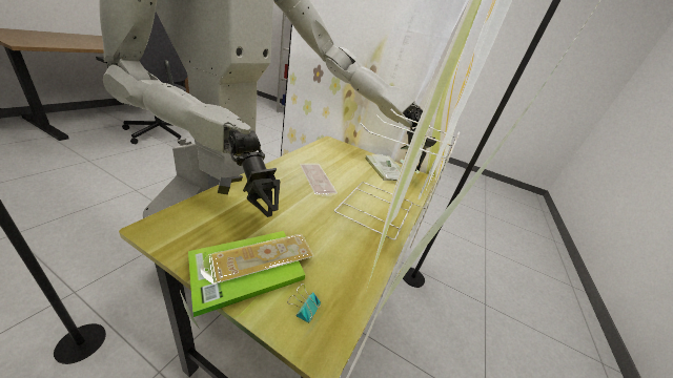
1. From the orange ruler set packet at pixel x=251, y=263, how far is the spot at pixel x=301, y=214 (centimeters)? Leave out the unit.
24.6
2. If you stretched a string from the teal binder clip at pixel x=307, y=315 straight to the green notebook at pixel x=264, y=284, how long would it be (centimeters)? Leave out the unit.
11.2
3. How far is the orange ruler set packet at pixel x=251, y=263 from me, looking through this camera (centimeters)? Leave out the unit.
56.9
